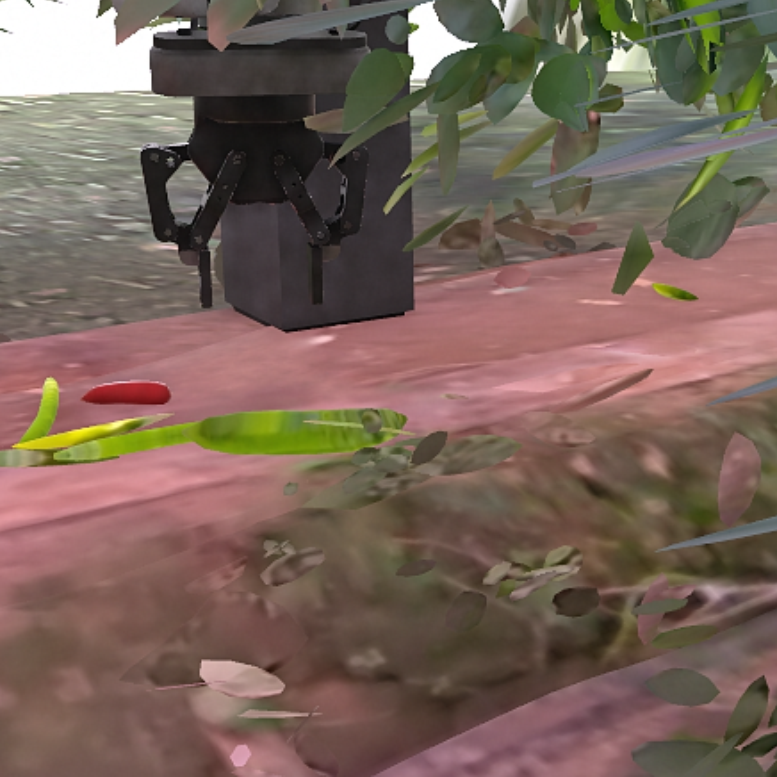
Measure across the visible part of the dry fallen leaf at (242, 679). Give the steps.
Real size ≈ 4.1 cm
Opposite edges: (199, 674), (285, 685)
Size in the image = √((285 − 199)² + (685 − 674)²) = 87 px
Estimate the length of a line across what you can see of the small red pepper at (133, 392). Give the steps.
Real size ≈ 6.0 cm
Opposite edges: (85, 392), (171, 392)
Size in the image = 171 − 85 = 86 px
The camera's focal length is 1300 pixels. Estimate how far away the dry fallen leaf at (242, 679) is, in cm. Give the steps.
Depth = focal length × real size / size in the image = 1300 × 4.1 / 87 = 61.3 cm
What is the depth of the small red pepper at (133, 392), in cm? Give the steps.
Depth = focal length × real size / size in the image = 1300 × 6.0 / 86 = 90.7 cm
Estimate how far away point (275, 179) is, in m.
0.825
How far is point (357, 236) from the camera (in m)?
1.143
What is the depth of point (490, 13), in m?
0.524
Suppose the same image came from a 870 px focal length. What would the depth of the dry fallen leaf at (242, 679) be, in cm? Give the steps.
Depth = focal length × real size / size in the image = 870 × 4.1 / 87 = 41.0 cm
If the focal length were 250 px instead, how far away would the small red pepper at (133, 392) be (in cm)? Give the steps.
Depth = focal length × real size / size in the image = 250 × 6.0 / 86 = 17.4 cm
